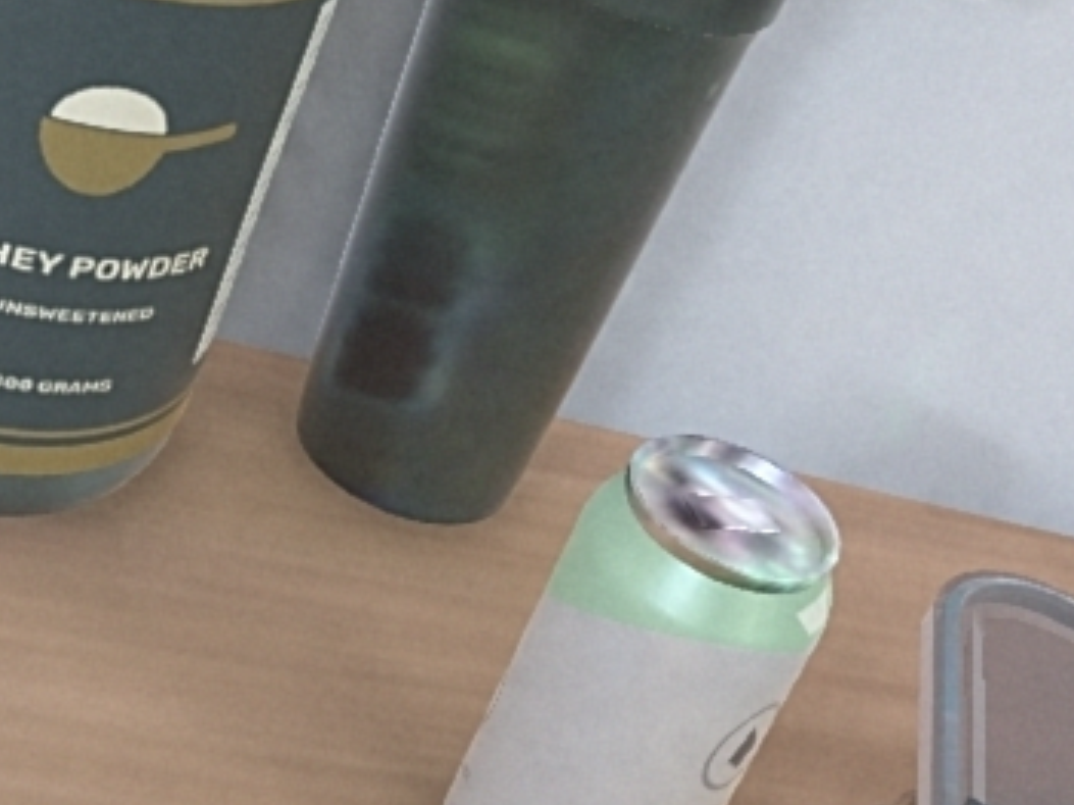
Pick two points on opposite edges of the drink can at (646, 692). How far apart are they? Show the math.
Real span ≈ 6.2 cm
Opposite edges: (523, 631), (758, 748)
Span in the image = sqrt((758 - 523)^2 + (748 - 631)^2) = 263 px
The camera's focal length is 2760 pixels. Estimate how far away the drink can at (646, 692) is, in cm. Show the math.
Depth = focal length * real span / span in the image = 2760 * 6.2 / 263 = 65.1 cm
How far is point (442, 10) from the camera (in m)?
0.73
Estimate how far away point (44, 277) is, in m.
0.68
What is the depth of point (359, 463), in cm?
79.3
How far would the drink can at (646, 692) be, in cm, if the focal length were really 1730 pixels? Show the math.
Depth = focal length * real span / span in the image = 1730 * 6.2 / 263 = 40.8 cm
